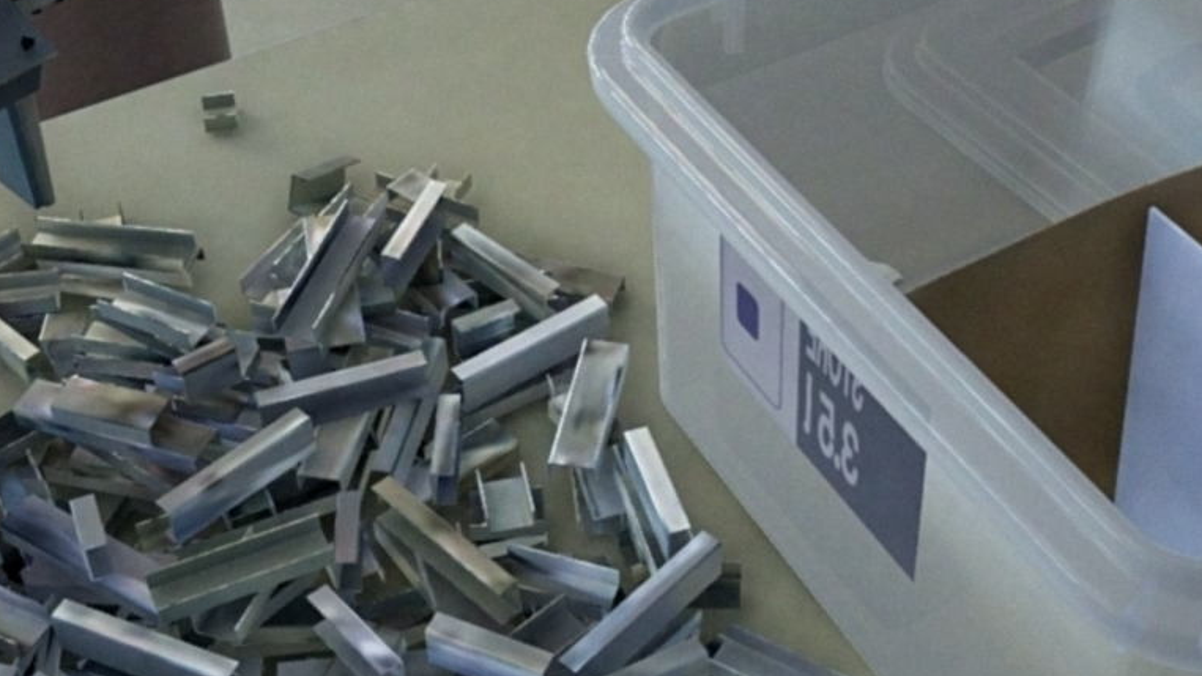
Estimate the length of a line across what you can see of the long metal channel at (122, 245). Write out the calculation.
Real size ≈ 5.0 cm
Edges: (36, 237), (195, 253)
Size in the image = √((195 − 36)² + (253 − 237)²) = 160 px
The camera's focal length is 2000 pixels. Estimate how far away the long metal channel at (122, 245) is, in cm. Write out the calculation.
Distance = focal length × real size / size in the image = 2000 × 5.0 / 160 = 62.5 cm
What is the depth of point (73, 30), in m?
0.925
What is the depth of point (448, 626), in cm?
46.9
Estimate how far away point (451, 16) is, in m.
0.713
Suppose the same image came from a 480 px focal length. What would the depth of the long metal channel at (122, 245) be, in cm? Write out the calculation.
Distance = focal length × real size / size in the image = 480 × 5.0 / 160 = 15.0 cm
